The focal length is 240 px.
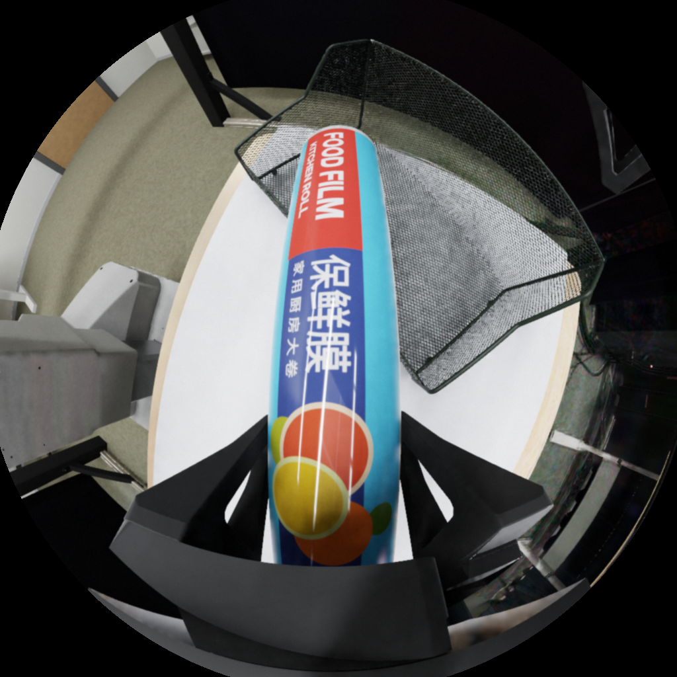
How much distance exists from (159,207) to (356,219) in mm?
1308

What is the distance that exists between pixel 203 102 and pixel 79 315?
43.87 inches

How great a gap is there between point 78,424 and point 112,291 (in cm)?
38.2

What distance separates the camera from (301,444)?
76 mm

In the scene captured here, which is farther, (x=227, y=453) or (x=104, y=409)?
(x=104, y=409)

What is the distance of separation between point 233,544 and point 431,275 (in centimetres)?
28.2

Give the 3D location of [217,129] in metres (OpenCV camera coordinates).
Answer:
(-0.651, -1.119, 0.859)

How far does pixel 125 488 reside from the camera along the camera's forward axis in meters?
0.843

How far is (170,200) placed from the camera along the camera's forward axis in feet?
2.804

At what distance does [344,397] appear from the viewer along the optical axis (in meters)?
0.079

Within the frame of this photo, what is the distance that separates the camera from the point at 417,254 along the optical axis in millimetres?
246

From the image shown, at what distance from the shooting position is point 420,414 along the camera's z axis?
0.257 metres

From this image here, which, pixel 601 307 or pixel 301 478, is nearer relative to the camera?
pixel 301 478

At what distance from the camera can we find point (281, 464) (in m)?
0.079

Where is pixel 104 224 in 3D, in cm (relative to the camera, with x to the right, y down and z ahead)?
(-136.0, -66.4, 84.5)

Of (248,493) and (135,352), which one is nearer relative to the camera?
(248,493)

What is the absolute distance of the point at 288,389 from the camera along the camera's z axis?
0.084 meters

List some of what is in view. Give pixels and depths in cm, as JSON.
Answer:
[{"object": "black wire mesh basket", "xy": [594, 284], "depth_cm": 9.9}]
